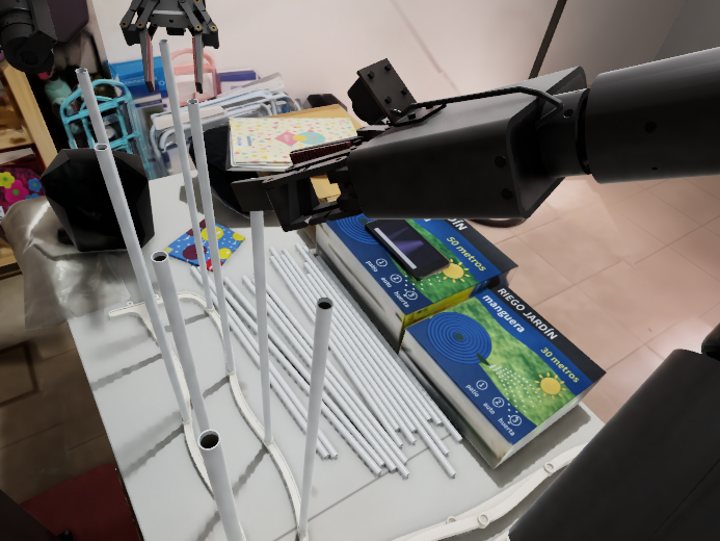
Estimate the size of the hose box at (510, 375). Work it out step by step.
True span ≈ 25.2 cm
Edge pixels: (452, 307), (551, 423)
Apparent span = √((551 − 452)² + (423 − 307)²) = 153 px
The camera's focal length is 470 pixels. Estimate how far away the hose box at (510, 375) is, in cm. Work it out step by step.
Distance from the camera = focal length × true span / apparent span = 470 × 25.2 / 153 = 77.4 cm
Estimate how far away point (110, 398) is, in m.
0.774
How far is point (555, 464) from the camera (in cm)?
74.2
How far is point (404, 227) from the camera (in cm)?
94.8
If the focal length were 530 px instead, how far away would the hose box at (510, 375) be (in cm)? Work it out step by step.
Distance from the camera = focal length × true span / apparent span = 530 × 25.2 / 153 = 87.3 cm
